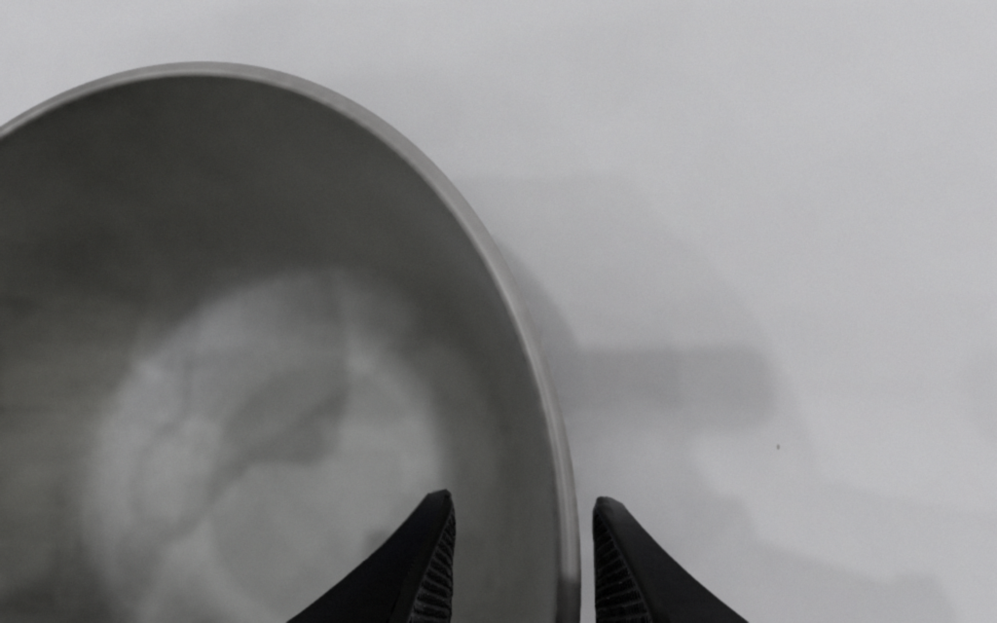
Tell me if the tool tip is pointed at pixel (x=653, y=93) with no more than 0.05m of miss. True or false?
False

Distance and direction, both horizontal and vertical, from the gripper's aim to pixel (x=21, y=45)? Give it in m. Round it.
Left 0.28m, then up 0.14m

How far should I advance the hand so its fingertips are level with pixel (x=896, y=458)? Give it in m. Round it.
0.05m

Lateral offset, tool tip to pixel (x=896, y=458)? Give it in m. Round it.
Right 0.11m

Along the gripper's pointing direction, how far is the fingertip plane from pixel (x=21, y=45)? Give it in m. Round it.
0.22m

